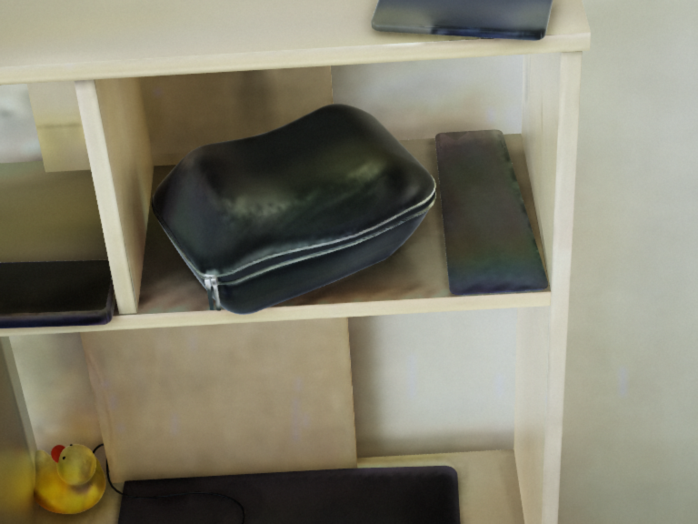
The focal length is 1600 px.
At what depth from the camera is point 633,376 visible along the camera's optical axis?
1945 mm

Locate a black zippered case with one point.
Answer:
(297, 207)

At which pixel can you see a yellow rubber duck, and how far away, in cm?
[75, 476], 187.6 cm

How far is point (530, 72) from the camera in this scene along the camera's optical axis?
60.62 inches

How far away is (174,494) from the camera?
6.270 ft

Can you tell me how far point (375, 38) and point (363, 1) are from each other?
60mm

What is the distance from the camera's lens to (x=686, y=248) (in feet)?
5.966

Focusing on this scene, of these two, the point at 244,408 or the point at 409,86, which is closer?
the point at 409,86

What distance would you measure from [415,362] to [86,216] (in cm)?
50.1

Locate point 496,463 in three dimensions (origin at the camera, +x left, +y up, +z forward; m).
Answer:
(-0.180, -0.245, 1.943)

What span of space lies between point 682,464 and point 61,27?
1.081 meters

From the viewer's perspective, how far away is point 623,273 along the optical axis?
1.838m

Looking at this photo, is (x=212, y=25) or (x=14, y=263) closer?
(x=212, y=25)

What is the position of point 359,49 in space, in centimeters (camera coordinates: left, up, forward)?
(-0.8, 17.1, 129.0)

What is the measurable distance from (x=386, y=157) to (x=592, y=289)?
49.6 cm

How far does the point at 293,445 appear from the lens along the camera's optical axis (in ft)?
6.282

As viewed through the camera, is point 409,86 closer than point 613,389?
Yes

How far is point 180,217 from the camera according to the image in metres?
1.436

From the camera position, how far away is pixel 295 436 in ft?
6.250
